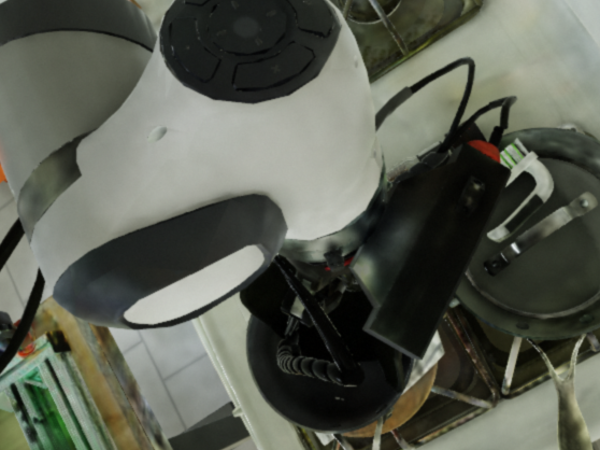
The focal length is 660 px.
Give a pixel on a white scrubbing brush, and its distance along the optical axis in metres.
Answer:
[530, 209], 0.641 metres

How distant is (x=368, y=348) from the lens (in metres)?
0.68

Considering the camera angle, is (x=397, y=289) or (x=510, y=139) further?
(x=510, y=139)

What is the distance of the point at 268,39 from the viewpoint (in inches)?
9.82

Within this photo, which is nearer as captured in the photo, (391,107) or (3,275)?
(391,107)

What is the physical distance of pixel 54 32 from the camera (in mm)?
311

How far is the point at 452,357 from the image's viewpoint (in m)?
0.74

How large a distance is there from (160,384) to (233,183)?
1.67 m

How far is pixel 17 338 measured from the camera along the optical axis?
0.39 metres

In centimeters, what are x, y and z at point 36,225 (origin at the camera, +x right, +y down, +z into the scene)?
(-11.4, 0.0, 28.7)

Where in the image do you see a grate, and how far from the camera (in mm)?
(448, 393), 685 mm

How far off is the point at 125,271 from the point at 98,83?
0.292ft

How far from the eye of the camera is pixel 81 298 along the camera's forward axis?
0.927 feet

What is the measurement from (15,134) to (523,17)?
0.62 m

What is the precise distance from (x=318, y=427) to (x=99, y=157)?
431 millimetres

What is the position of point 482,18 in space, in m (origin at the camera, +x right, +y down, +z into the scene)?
(0.211, -0.239, 0.757)

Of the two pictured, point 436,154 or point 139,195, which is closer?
point 139,195

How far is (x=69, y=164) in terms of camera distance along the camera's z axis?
282 mm

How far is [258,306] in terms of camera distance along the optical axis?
0.64m
